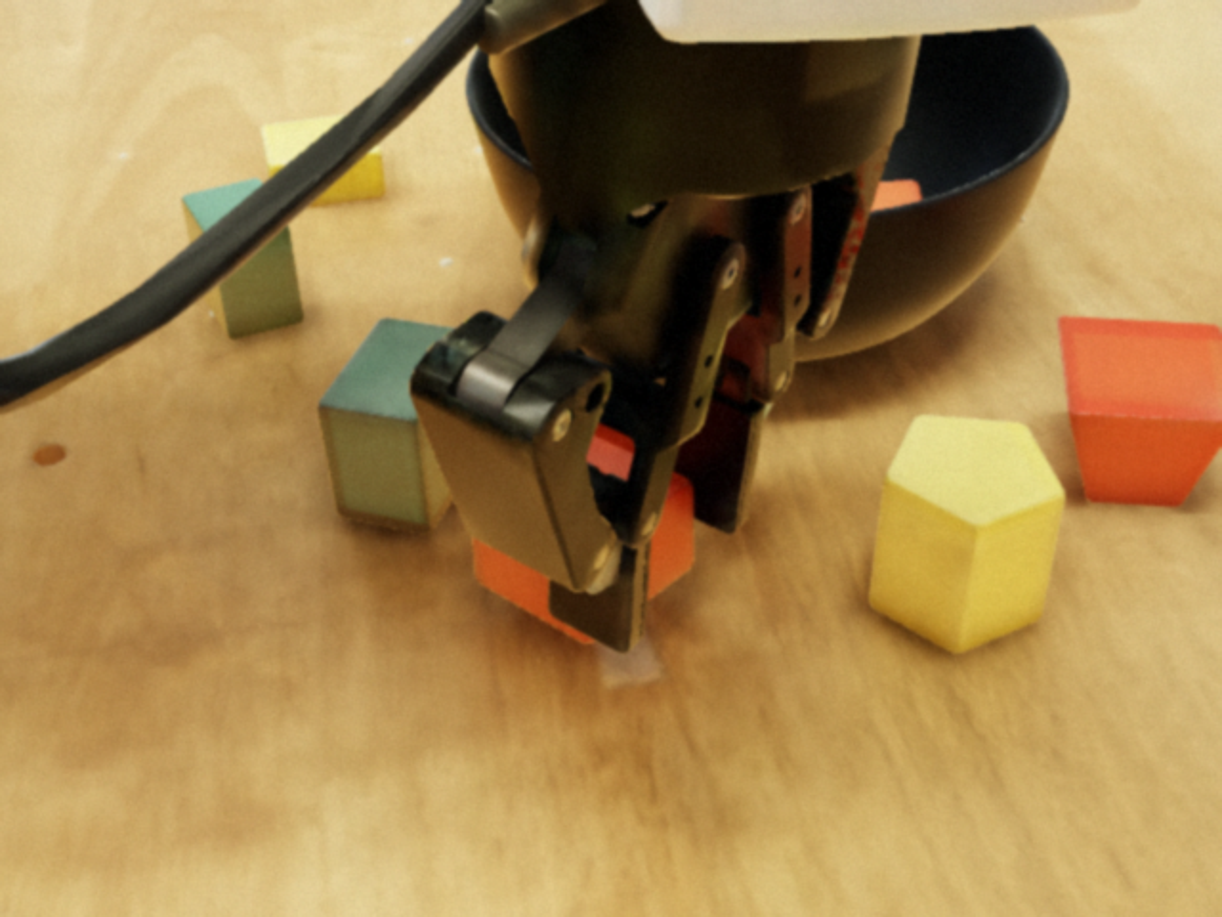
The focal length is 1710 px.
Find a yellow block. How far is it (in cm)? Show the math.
Position in the image: (963, 577)
Opposite edges: (953, 652), (982, 420)
Span in pixels = sqrt((982 - 953)**2 + (652 - 420)**2) = 234 px
True span ~ 5.4 cm
Distance = focal length * true span / span in pixels = 1710 * 5.4 / 234 = 39.5 cm
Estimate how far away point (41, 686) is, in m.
0.400
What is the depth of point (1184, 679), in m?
0.392
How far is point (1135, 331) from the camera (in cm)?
44.4
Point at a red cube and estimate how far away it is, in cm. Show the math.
Position in the image: (1146, 455)
Opposite edges: (1139, 320), (1139, 503)
Span in pixels = 503 - 320 = 183 px
True span ~ 4.8 cm
Distance = focal length * true span / span in pixels = 1710 * 4.8 / 183 = 44.9 cm
